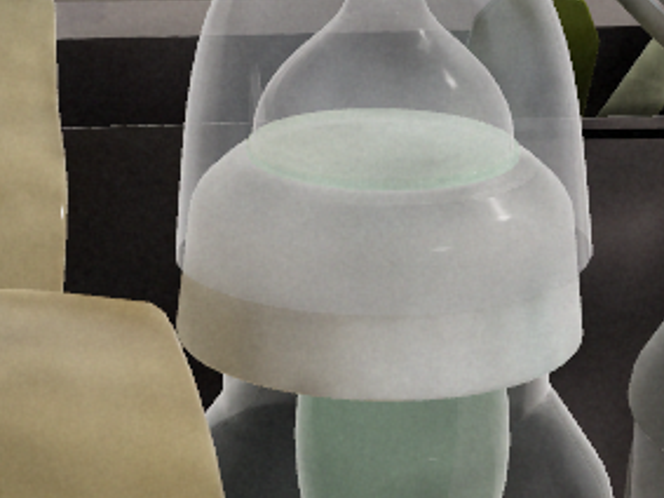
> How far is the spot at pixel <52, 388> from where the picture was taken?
around 25.9 cm
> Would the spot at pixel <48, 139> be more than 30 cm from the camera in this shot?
yep
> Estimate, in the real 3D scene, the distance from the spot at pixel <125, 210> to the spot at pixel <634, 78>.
around 10.3 cm
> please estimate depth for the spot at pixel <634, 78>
around 52.5 cm
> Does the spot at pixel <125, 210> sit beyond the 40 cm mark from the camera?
yep
